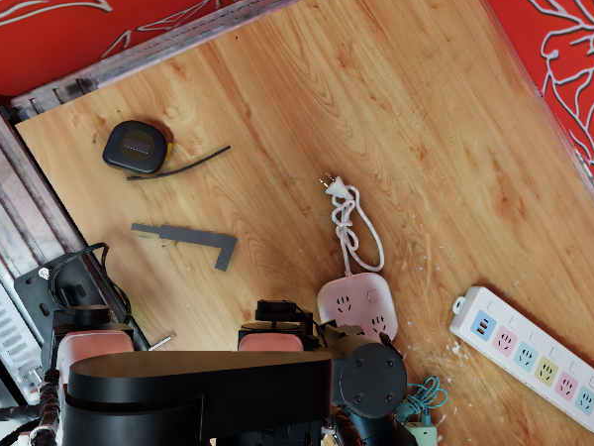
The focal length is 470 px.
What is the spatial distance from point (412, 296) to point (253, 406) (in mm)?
489

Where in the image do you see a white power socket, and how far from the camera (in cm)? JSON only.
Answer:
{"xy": [347, 295], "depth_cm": 61.4}

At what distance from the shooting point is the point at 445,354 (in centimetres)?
67.5

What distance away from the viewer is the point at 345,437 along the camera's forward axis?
0.23 m

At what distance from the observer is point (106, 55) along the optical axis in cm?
64.7

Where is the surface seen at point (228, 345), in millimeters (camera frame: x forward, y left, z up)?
(605, 85, -154)

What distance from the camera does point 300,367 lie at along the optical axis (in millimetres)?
231

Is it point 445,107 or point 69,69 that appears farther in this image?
point 445,107

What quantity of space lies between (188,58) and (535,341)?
2.087ft

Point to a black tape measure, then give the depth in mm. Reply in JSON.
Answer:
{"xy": [127, 151], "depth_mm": 566}

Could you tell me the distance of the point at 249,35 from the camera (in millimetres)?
649

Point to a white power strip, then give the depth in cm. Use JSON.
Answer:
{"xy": [526, 347], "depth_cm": 67.1}

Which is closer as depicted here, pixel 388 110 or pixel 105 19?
pixel 105 19

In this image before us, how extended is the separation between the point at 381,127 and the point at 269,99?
17.1 centimetres

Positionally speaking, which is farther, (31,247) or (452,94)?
(452,94)

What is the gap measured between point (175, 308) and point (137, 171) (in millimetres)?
174

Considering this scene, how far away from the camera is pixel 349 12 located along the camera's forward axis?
27.05 inches

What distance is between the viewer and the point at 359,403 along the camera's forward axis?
38.1 centimetres

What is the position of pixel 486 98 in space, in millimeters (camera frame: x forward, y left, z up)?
(731, -311, 203)

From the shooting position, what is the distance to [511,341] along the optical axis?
66.6cm
